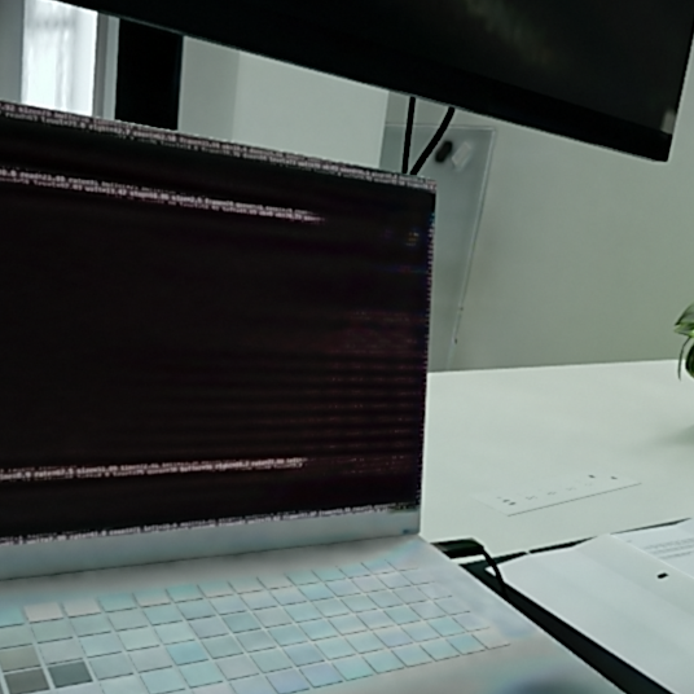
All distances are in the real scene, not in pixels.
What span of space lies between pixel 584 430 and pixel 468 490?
0.446 m

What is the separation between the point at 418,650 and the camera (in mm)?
444

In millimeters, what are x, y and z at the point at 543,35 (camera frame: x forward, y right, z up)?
(480, 109, 172)

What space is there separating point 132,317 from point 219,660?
0.193 meters

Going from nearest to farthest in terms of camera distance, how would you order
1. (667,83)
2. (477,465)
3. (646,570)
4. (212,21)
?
(212,21)
(667,83)
(646,570)
(477,465)

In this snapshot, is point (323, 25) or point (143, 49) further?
point (143, 49)

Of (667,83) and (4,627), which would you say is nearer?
(4,627)

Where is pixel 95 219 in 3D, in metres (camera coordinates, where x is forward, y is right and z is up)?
(0.475, -0.135, 0.068)

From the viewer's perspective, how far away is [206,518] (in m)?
0.512

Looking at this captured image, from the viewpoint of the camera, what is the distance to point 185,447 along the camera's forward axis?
50.4cm

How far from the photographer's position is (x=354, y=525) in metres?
0.566

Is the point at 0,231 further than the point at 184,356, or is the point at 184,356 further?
the point at 184,356

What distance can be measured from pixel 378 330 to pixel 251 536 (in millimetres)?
157

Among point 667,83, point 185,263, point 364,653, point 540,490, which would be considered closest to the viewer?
point 364,653

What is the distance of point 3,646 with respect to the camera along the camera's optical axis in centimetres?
39.8

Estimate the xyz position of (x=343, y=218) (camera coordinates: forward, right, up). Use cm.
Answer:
(55.5, -0.2, 8.2)

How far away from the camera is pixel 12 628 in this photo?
0.413m

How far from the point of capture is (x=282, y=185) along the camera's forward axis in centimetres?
53.2

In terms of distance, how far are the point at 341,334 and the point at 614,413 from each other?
3.861 feet

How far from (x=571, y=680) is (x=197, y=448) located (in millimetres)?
248

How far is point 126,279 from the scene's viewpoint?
485mm

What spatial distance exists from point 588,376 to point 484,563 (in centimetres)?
115.1

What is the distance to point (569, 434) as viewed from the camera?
4.656 ft
